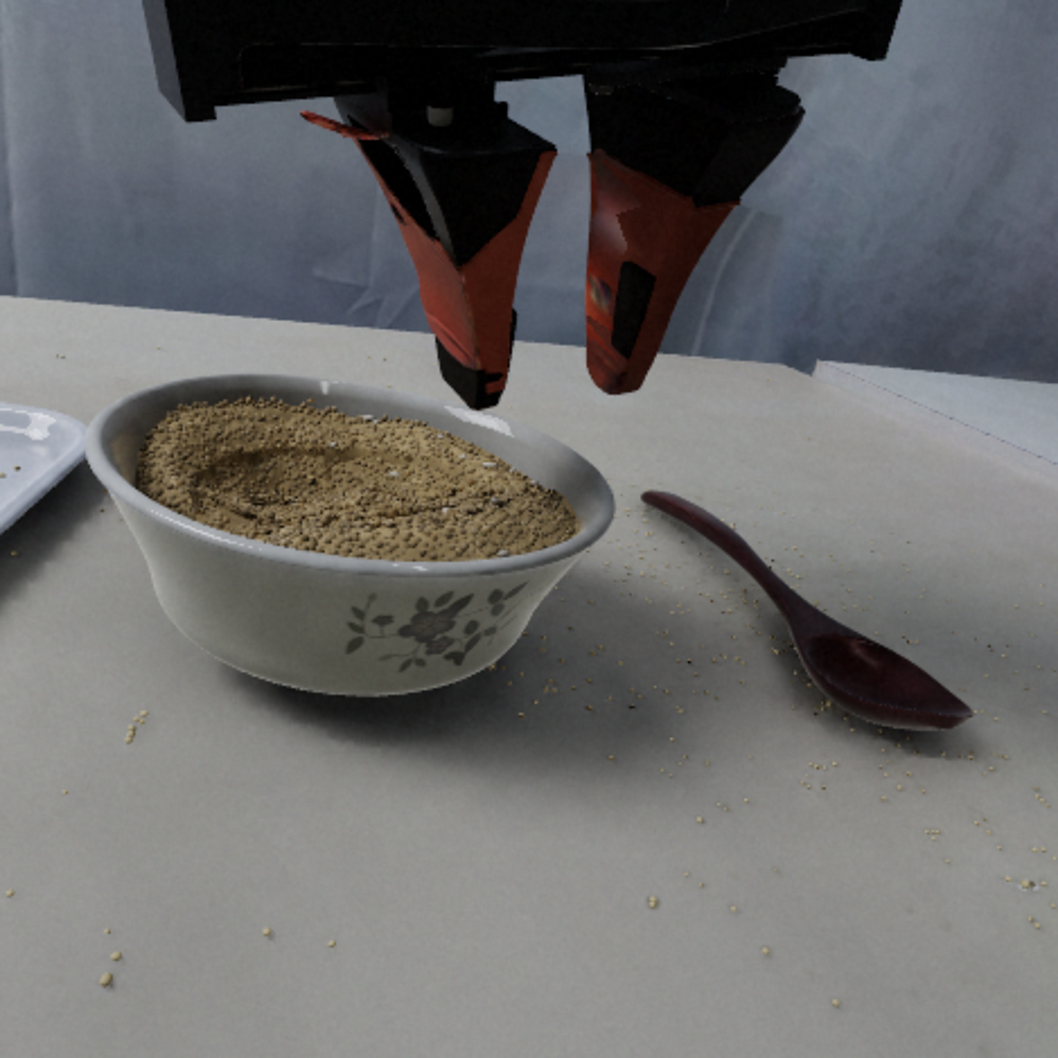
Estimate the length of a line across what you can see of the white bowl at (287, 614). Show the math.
Actual size ~ 9.2 cm
Opposite edges: (117, 507), (566, 571)
Size in the image = sqrt((566 - 117)**2 + (571 - 507)**2) = 454 px
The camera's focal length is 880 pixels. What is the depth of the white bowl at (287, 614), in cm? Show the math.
Distance from the camera = focal length * actual size / size in the image = 880 * 9.2 / 454 = 17.8 cm
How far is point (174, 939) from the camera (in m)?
0.149
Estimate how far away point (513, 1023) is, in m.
0.146
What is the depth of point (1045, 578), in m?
0.397
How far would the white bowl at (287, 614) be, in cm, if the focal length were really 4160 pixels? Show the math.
Distance from the camera = focal length * actual size / size in the image = 4160 * 9.2 / 454 = 84.3 cm
